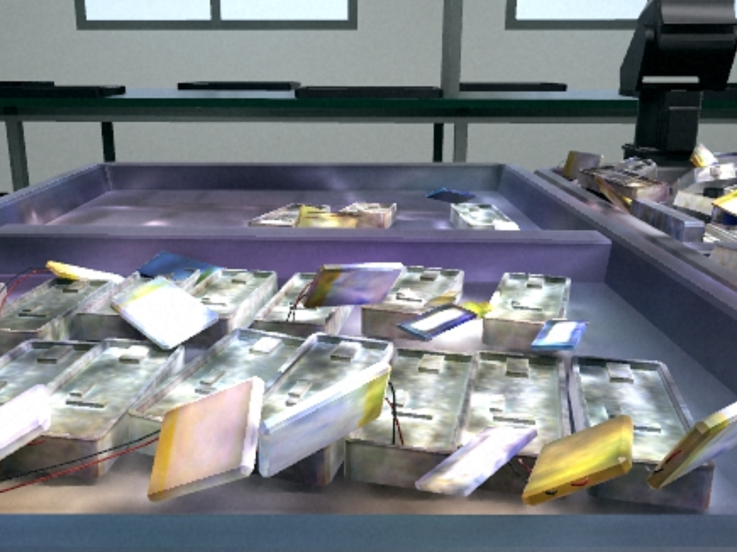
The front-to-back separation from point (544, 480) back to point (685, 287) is 11.7 cm.
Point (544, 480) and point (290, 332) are 11.8 cm apart.
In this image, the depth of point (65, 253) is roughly 32.6 cm.
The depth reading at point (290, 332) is 23.8 cm.
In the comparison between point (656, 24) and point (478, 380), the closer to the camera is point (478, 380).
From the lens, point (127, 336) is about 24.4 cm away.
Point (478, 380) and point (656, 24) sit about 57.9 cm from each other.
